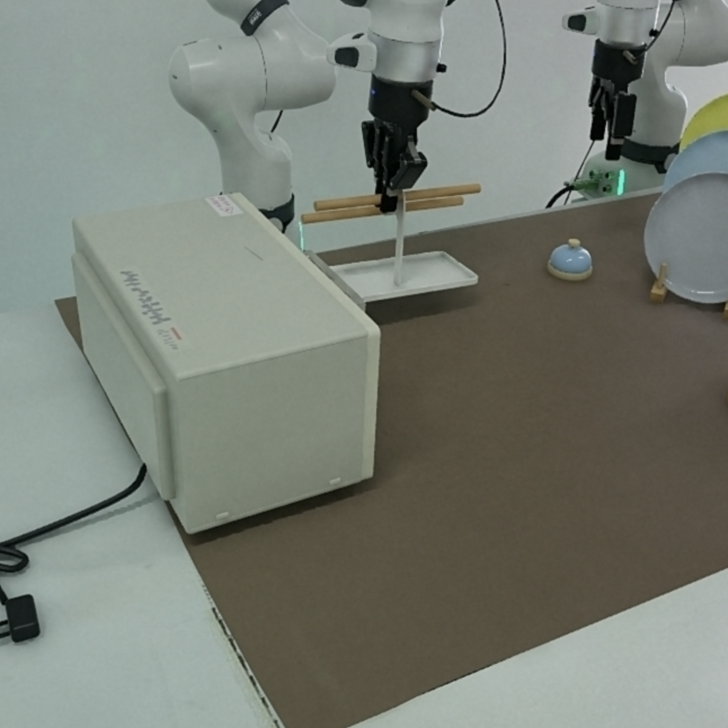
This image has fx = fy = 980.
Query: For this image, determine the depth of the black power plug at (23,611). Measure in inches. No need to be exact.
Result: 33 inches
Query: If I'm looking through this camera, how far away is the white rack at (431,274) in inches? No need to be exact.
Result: 54 inches
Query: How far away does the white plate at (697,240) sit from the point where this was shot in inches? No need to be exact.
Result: 55 inches
